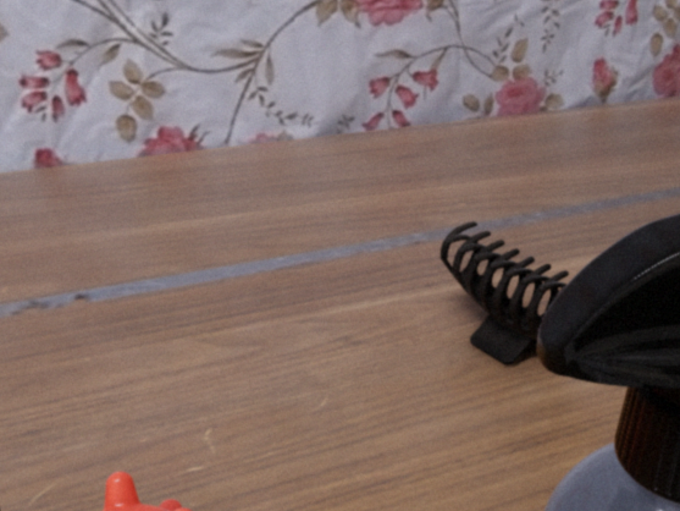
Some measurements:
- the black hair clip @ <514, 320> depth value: 39.5cm
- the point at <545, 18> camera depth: 82.0cm
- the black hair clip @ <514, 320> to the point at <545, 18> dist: 53.5cm
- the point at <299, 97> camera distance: 77.6cm
